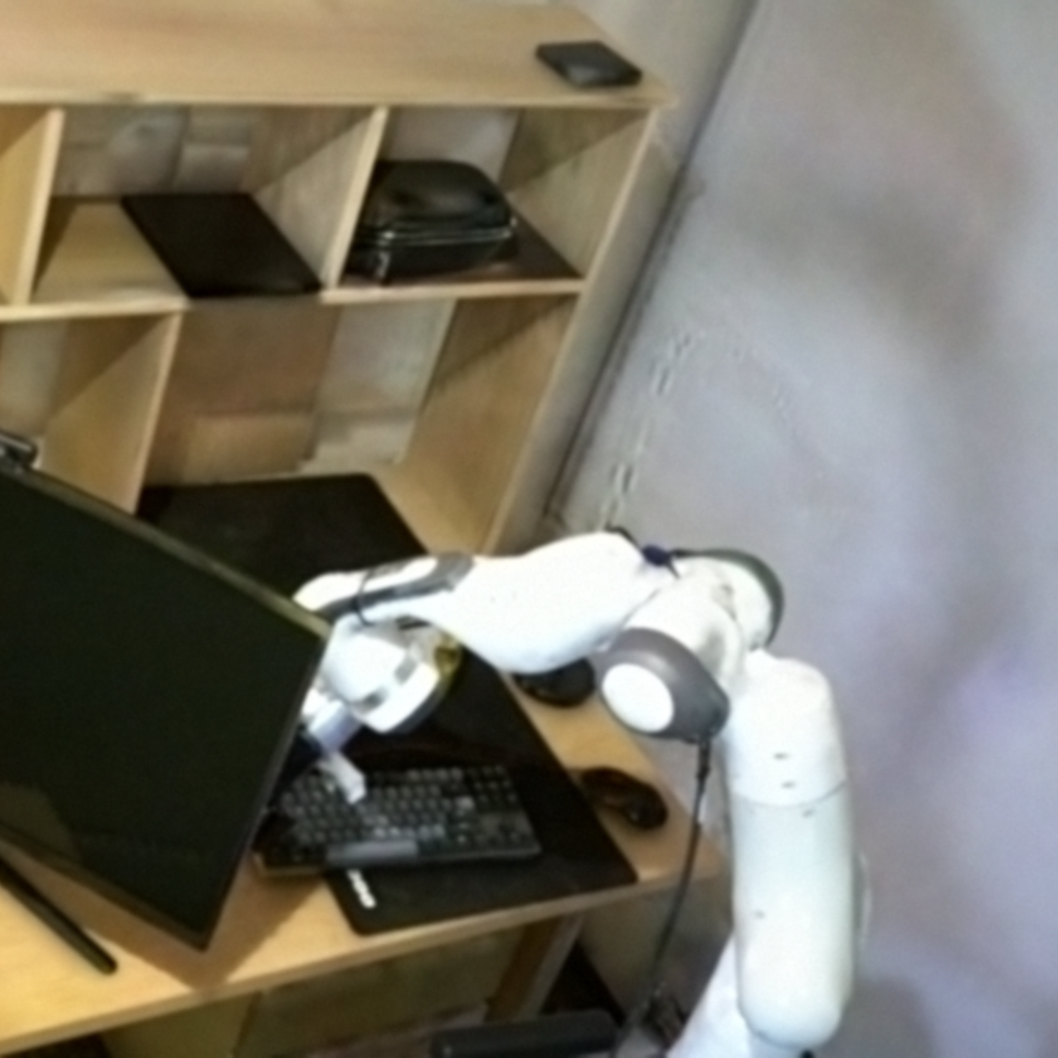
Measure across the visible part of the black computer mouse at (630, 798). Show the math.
Real span ≈ 12.0 cm
Endpoints: (584, 770), (666, 819)
Span in pixels = sqrt((666 - 584)^2 + (819 - 770)^2) = 96 px
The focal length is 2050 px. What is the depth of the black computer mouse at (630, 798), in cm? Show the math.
Depth = focal length * real span / span in pixels = 2050 * 12.0 / 96 = 256.2 cm
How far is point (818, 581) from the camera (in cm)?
285.6
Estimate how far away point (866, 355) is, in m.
2.74
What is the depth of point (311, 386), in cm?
288.0
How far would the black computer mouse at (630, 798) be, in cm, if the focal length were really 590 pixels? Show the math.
Depth = focal length * real span / span in pixels = 590 * 12.0 / 96 = 73.8 cm
